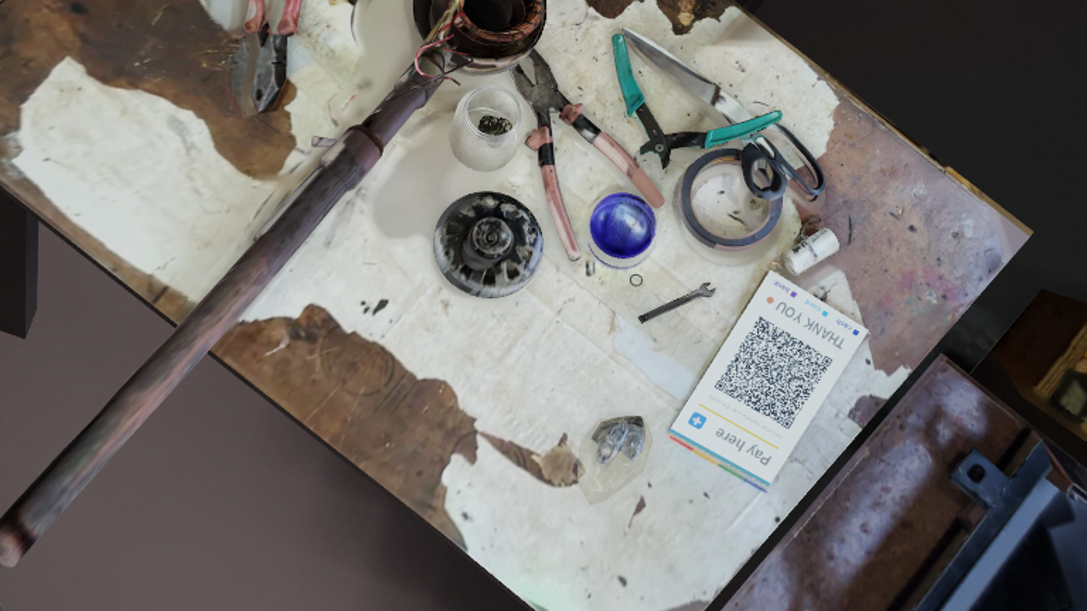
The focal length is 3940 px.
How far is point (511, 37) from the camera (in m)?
4.403
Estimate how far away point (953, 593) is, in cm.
423.3
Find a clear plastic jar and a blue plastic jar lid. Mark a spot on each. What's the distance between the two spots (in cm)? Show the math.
Clear plastic jar: pixel (479, 159), depth ≈ 438.5 cm
Blue plastic jar lid: pixel (619, 232), depth ≈ 443.0 cm
Difference across the image ≈ 17.6 cm
Depth difference = 443.0 − 438.5 = 4.5 cm
Straight-line distance = √(difference across the image² + depth difference²) = √(17.6² + 4.5²) = 18.2 cm
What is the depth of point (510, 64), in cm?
441.7
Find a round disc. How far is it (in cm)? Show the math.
Position in the image: (505, 231)
Opposite edges: (433, 244), (543, 244)
Span in the image = 543 − 433 = 110 px
Real span ≈ 12.3 cm
Depth = focal length × real span ÷ span in the image = 3940 × 12.3 ÷ 110 = 440.6 cm
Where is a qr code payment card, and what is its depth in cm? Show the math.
Position in the image: (746, 405)
Opposite edges: (718, 459), (819, 299)
Span in the image = √((819 − 718)² + (459 − 299)²) = 189 px
Real span ≈ 22.2 cm
Depth = focal length × real span ÷ span in the image = 3940 × 22.2 ÷ 189 = 462.8 cm
